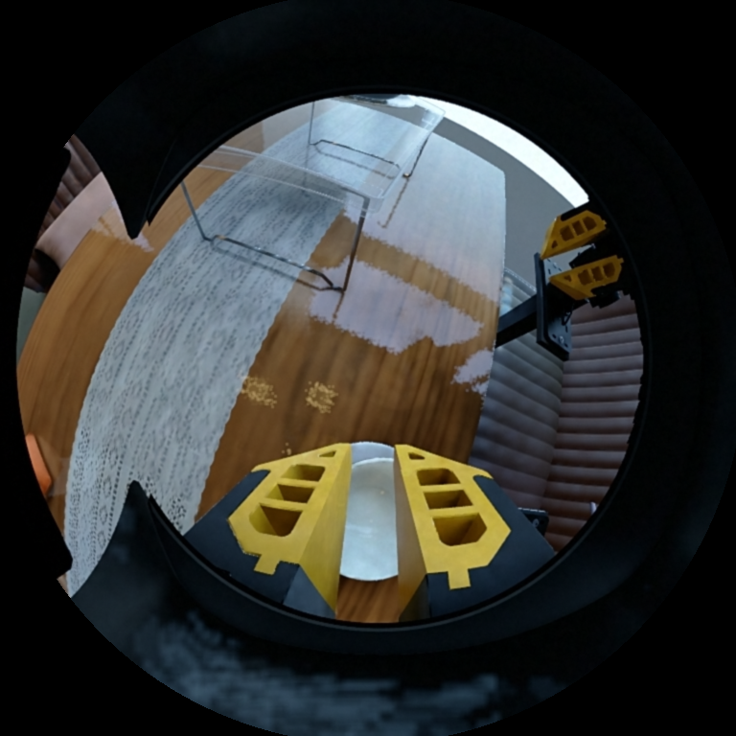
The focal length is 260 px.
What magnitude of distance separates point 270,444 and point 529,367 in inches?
32.91

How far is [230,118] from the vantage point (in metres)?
0.009

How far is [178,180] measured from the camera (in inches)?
0.37

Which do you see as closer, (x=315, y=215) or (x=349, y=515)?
(x=349, y=515)

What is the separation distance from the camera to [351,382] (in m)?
0.262

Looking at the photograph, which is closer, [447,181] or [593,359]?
[447,181]

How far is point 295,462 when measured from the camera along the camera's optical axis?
0.247ft

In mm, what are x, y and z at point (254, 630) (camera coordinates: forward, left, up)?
(10, 8, -18)

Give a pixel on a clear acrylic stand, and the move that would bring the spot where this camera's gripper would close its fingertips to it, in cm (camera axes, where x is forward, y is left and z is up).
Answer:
[353, 151], offset (6.4, 1.3, 21.0)

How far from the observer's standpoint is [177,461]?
0.199 m

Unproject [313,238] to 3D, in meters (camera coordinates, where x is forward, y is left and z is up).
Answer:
(0.294, 0.068, 0.163)

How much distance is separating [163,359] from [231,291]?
10.8 centimetres

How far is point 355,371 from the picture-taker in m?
0.266

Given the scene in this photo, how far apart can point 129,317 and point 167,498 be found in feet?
0.696

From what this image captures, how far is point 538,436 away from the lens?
2.296 feet

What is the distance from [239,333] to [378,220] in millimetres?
241

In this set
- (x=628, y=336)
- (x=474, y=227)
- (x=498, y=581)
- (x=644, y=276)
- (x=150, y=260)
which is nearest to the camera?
(x=644, y=276)

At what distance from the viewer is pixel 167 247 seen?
0.244m
